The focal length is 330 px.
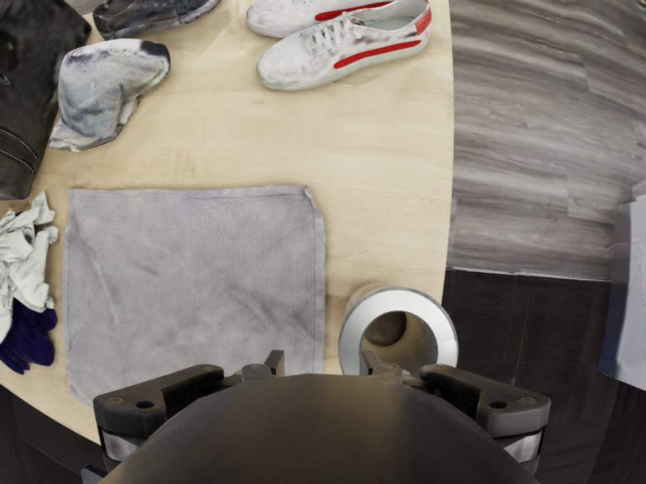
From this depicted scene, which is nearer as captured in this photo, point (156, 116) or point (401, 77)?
point (401, 77)

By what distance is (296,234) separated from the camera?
0.394 meters

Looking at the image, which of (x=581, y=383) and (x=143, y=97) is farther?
(x=581, y=383)

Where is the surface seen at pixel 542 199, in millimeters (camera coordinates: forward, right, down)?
(1194, 927, -180)

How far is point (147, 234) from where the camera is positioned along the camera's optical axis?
412 millimetres

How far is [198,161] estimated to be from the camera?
41.6 centimetres

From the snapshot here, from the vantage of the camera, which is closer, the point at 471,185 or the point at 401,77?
the point at 401,77

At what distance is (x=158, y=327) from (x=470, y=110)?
1371 mm

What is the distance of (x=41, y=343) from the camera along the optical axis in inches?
15.64

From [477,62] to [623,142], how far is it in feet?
2.930

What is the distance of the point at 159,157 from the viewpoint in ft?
1.383

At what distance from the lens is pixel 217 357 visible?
15.41 inches

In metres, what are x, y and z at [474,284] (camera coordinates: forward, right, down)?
(1.198, 0.587, 0.165)

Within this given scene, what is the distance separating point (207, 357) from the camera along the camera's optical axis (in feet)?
1.286

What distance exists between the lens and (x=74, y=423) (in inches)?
15.97

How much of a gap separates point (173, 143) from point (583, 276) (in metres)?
1.562

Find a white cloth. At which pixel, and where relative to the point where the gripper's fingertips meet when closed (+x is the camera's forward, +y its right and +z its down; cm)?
(24,271), offset (19.8, -46.2, -2.3)

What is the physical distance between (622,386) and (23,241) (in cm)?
220.7
